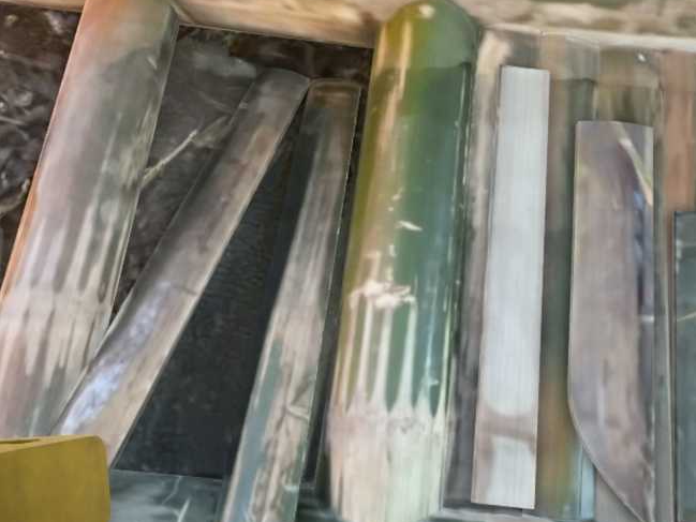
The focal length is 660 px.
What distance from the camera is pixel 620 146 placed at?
1.570ft

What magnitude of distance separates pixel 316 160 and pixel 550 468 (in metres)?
0.30

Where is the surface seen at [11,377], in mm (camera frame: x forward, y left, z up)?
(444, 221, -77)

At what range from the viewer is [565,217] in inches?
18.83

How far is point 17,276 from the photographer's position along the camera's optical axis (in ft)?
1.54

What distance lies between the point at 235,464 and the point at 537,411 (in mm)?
198

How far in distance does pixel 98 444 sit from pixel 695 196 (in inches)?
19.25

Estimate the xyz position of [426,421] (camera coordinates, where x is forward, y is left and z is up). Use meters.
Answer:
(0.421, -0.051, -0.103)

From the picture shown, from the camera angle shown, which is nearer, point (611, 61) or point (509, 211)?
point (509, 211)

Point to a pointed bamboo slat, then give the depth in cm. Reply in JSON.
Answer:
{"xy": [617, 361], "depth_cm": 43.4}

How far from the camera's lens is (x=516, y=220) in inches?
18.42

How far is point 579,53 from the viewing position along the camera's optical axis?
0.51 m

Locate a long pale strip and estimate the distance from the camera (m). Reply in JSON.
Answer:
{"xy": [498, 391], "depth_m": 0.434}

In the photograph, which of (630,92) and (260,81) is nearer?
(630,92)

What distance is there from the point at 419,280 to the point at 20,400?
274 millimetres

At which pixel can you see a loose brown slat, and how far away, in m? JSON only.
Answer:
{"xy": [156, 323], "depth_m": 0.470}

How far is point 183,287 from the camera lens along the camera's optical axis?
1.595ft

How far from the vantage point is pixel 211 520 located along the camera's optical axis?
0.41 meters

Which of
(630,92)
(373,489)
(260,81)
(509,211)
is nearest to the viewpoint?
(373,489)

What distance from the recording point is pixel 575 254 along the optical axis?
462 millimetres
